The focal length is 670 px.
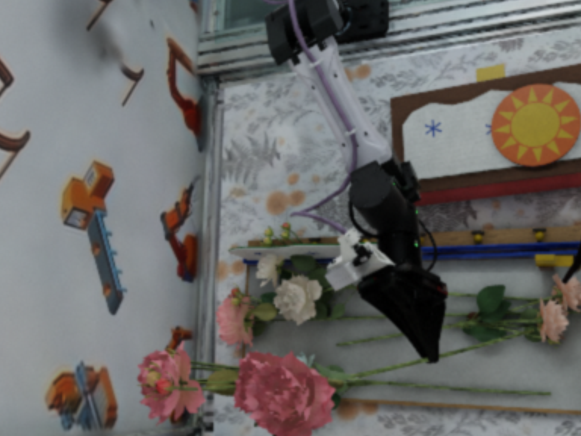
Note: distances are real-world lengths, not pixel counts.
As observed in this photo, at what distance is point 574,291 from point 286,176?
1.823ft

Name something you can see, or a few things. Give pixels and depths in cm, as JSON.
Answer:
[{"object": "white flower sprig", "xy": [313, 282], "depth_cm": 112.5}, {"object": "pink flower sprig", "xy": [285, 394], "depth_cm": 55.3}, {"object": "disc", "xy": [534, 115], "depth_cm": 101.8}, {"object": "chest", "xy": [571, 173], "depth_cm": 99.0}, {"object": "peach flower sprig", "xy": [556, 314], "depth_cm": 97.3}, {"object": "flat white panel", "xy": [459, 130], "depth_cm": 106.6}]

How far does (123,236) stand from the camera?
1.154 meters

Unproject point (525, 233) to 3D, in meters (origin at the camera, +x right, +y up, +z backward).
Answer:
(0.378, -0.026, -1.066)

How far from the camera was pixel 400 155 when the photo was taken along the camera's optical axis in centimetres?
110.2

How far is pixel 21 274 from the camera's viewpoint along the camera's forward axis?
3.084 feet

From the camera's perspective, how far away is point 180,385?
59.3cm

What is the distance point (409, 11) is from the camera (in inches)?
49.22

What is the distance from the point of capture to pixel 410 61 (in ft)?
4.021

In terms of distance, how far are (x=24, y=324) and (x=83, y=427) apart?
0.206m

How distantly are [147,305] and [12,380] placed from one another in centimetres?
32.3

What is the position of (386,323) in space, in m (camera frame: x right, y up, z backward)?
(0.163, -0.180, -1.124)

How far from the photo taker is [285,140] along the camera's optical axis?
4.248 ft

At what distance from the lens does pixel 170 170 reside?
4.266 ft
